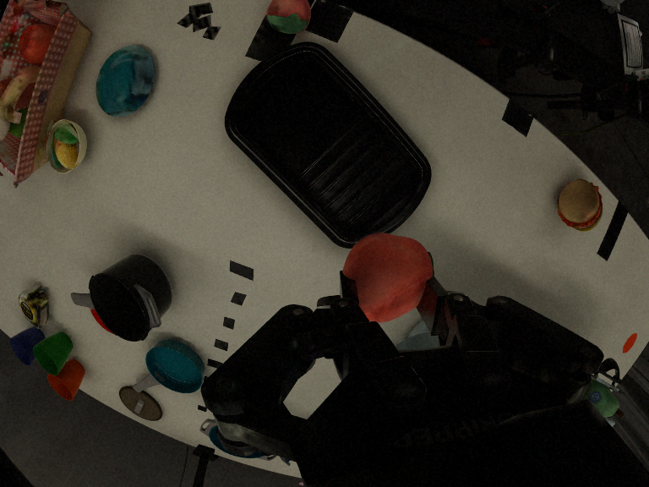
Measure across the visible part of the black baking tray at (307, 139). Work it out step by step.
Physical size ≈ 15.3 cm
Edge pixels: (282, 191), (375, 98)
Size in pixels = √((375 - 282)² + (191 - 98)²) = 132 px
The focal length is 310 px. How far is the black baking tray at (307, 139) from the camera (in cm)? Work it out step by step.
Depth = focal length · physical size / size in pixels = 310 · 15.3 / 132 = 35.9 cm
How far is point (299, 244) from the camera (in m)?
0.41
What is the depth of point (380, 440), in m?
0.06
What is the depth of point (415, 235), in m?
0.41
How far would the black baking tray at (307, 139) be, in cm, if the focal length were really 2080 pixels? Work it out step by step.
Depth = focal length · physical size / size in pixels = 2080 · 15.3 / 132 = 241.1 cm
